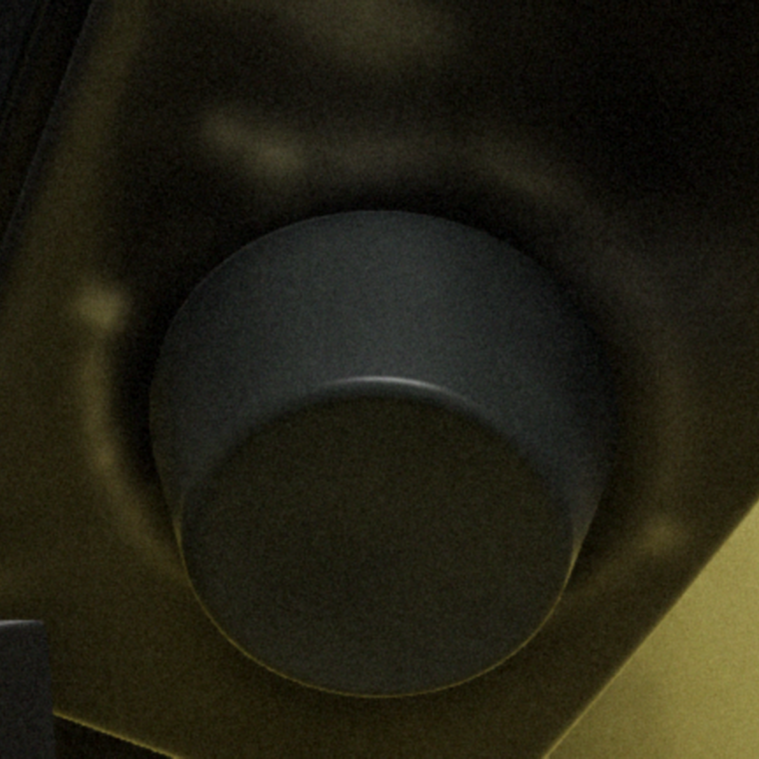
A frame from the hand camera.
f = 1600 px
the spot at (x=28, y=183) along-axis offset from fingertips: 0.012 meters
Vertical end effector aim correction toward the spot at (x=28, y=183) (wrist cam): up
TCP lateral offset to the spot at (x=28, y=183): left by 0.036 meters
